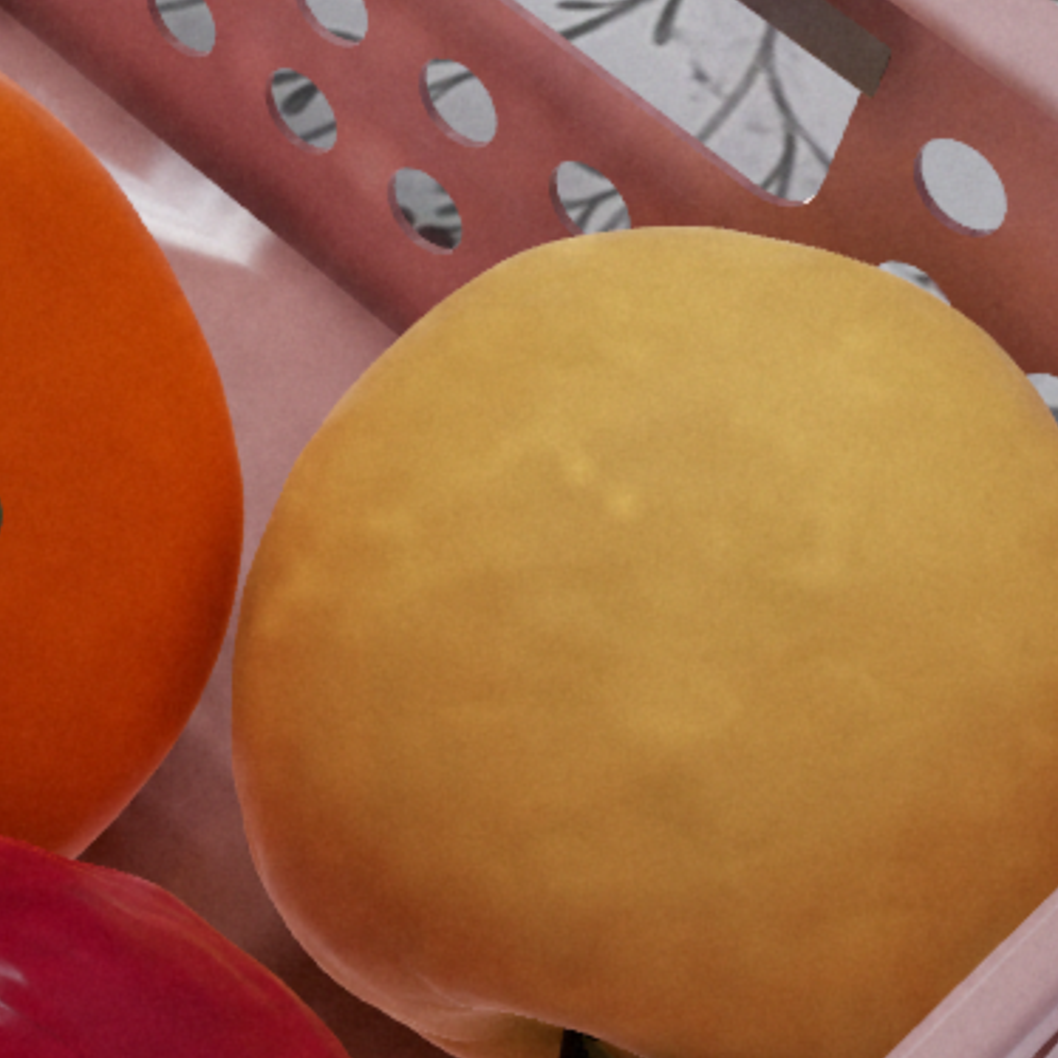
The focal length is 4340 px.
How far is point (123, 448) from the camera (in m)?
0.365
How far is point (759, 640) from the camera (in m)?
0.337
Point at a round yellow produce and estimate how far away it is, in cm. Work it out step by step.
Pixel: (660, 677)
Opposite edges: (346, 989), (998, 347)
Size in the image = √((998 - 346)² + (989 - 347)²) = 915 px
Actual size ≈ 7.6 cm
Distance = focal length × actual size / size in the image = 4340 × 7.6 / 915 = 36.0 cm
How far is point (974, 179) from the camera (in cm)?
46.8
